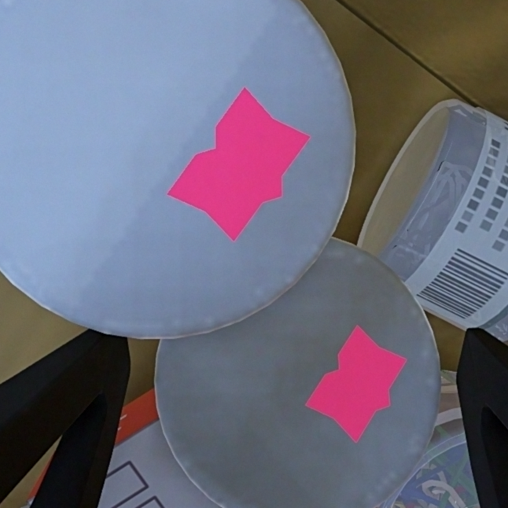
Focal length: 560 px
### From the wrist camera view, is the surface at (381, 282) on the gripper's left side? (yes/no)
No.

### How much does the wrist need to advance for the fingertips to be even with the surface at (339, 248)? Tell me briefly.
1.6 cm more.

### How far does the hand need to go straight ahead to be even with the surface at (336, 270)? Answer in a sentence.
It's 1.2 cm.

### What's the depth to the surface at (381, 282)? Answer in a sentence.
I'd estimate 11.7 cm.

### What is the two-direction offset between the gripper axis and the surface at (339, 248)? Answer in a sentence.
The alignment correction needed for the surface at (339, 248) in gripper coordinates is 1.0 cm to the right and 1.3 cm up.

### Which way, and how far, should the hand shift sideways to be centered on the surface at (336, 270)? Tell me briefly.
Roughly 0.9 cm to the right for the surface at (336, 270).

